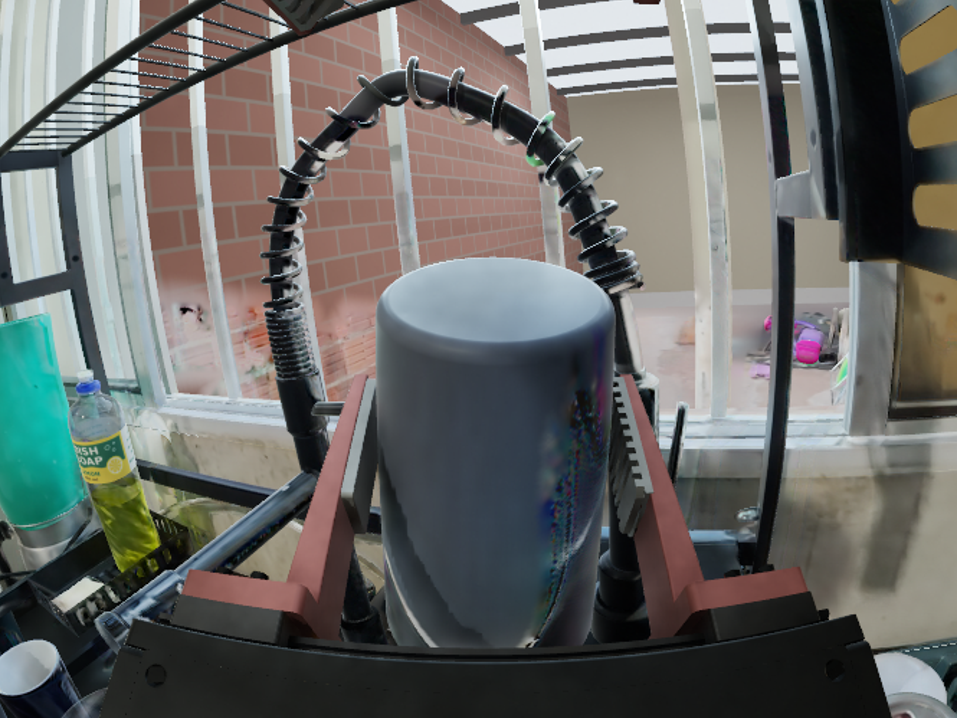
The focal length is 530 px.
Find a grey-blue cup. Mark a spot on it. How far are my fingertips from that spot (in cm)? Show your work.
Where the fingertips would meet: at (493, 401), depth ≈ 15.5 cm
Grey-blue cup: at (495, 389), depth ≈ 10.7 cm
Ahead = object depth − fingertip depth = 10.7 − 15.5 = -4.8 cm
Right of the fingertips ≈ 0.0 cm
Down from the fingertips ≈ -0.8 cm
Distance = √(ahead² + right² + down²) = √((-4.8)² + 0.0² + (-0.8)²) = 4.9 cm
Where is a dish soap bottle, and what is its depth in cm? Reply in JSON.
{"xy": [97, 420], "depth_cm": 40.2}
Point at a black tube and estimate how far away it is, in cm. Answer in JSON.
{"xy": [314, 456], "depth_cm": 33.6}
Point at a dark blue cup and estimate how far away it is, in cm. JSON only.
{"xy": [25, 681], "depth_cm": 29.4}
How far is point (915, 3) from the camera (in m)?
0.108
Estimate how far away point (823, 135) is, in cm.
15.8
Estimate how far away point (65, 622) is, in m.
0.353
